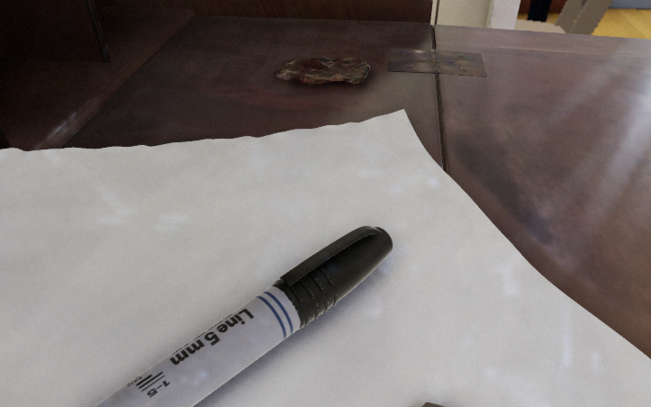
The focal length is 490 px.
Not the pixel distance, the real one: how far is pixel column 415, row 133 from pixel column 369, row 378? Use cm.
15.8 centimetres
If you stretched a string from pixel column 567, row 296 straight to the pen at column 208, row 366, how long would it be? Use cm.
13.8 centimetres
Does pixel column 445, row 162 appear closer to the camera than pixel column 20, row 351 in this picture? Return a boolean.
false
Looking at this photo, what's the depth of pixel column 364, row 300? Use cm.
19.2 centimetres
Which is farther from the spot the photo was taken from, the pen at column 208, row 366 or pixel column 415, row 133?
pixel column 415, row 133
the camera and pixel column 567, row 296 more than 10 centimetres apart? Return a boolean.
true
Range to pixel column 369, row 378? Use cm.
16.6 centimetres
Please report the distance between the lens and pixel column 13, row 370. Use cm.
17.0 centimetres
